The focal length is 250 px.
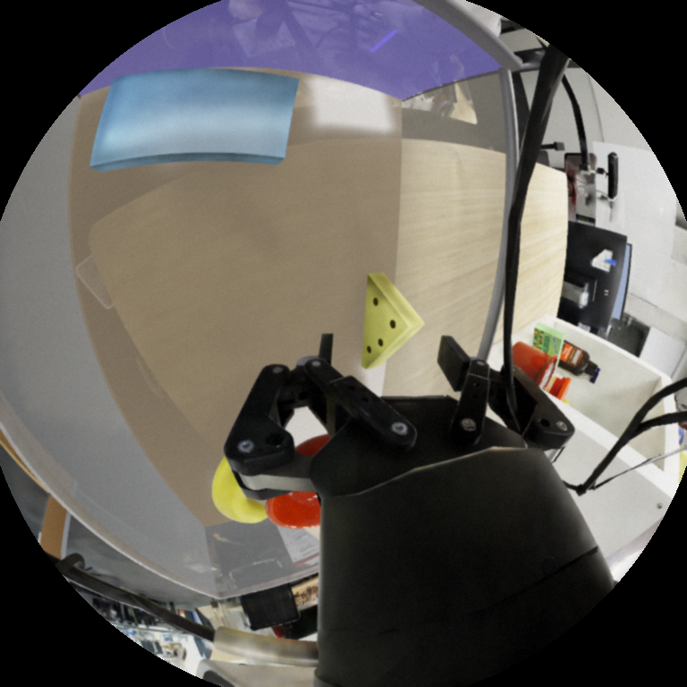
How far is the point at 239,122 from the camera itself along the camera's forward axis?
0.103 meters

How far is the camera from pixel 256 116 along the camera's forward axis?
0.348 ft

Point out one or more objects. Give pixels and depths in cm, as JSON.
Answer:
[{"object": "blue block", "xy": [168, 130], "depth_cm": 8.4}, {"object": "dark bottle", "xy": [576, 364], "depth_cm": 37.2}, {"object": "yellow wedge", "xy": [394, 325], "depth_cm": 19.6}]

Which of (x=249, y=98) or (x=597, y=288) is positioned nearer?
(x=249, y=98)

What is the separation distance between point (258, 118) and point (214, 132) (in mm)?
29

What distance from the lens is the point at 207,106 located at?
0.088 metres

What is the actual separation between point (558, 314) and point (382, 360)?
122.9 cm

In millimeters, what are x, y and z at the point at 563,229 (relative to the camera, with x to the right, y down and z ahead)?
(579, -301, 433)

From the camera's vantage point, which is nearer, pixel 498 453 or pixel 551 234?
pixel 498 453

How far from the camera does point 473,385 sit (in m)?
0.098

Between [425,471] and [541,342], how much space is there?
528 mm

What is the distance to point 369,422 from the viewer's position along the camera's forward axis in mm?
80

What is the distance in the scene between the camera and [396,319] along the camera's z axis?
0.193 m

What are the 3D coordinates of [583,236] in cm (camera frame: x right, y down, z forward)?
(80.7, -35.9, 51.1)

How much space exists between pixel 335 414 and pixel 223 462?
17.1cm

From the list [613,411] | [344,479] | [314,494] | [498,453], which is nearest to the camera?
[498,453]

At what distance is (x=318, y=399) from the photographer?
0.407 feet

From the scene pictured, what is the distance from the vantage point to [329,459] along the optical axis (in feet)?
0.239
